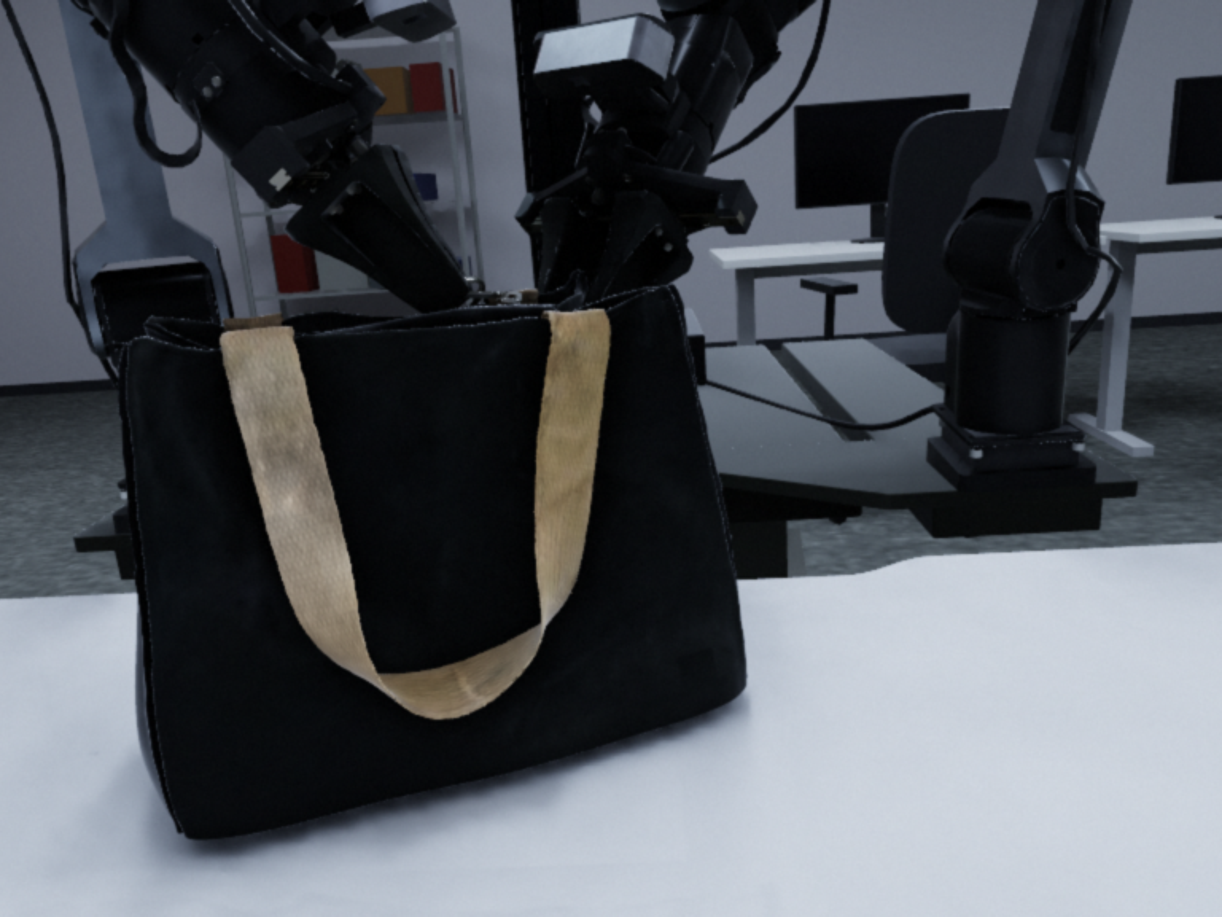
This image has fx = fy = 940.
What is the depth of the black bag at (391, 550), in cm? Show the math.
True size: about 23.2 cm
Opposite edges: (135, 584), (725, 508)
Apparent size = sqrt((725 - 135)^2 + (584 - 508)^2) = 595 px
Depth = focal length * true size / apparent size = 940 * 23.2 / 595 = 36.7 cm
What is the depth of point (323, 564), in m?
0.350
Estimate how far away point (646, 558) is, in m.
0.404
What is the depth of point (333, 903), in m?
0.328
